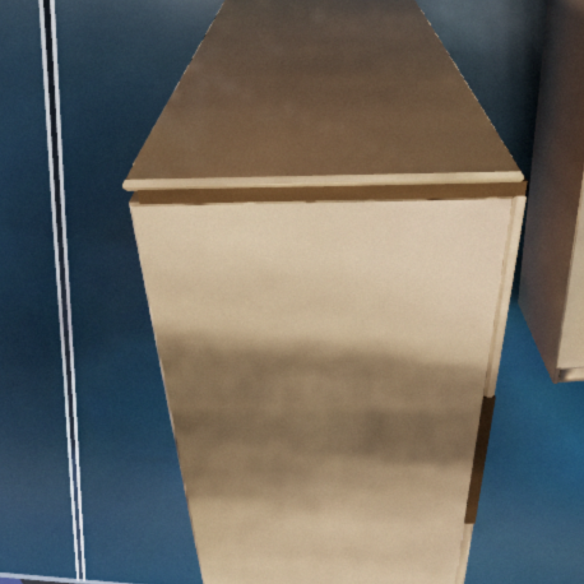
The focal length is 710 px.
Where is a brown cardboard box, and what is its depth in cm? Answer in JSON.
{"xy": [330, 522], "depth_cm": 14.2}
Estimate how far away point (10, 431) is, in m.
0.37
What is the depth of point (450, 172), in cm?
9.9
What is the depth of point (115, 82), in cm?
26.5
